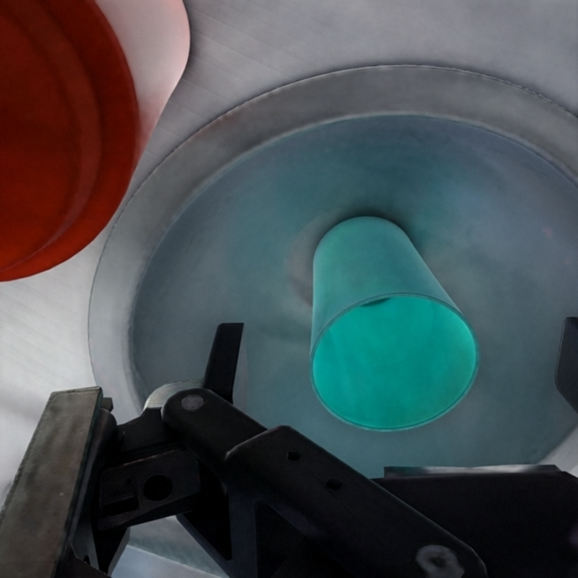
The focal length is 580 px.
The estimated distance from the teal cup @ (374, 292) to pixel (482, 390) is 8.7 centimetres.
From the lens, the teal cup @ (374, 292) is about 15.8 centimetres away.
The range from the camera to pixel (576, 83) is 13.7 centimetres.
Of pixel (364, 391) and pixel (482, 390), the one nearer the lens is pixel (364, 391).
Pixel (12, 555) lies at a distance from pixel (301, 113) of about 10.3 centimetres.
The distance between the lens and pixel (543, 249) is 19.0 centimetres.
